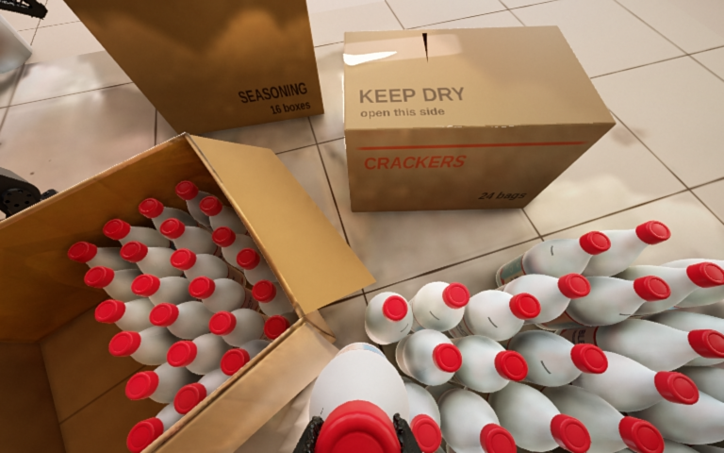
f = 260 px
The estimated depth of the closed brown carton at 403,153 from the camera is 0.424 m.
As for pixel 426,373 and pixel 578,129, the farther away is pixel 578,129.
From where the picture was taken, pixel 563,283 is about 0.316 m away.
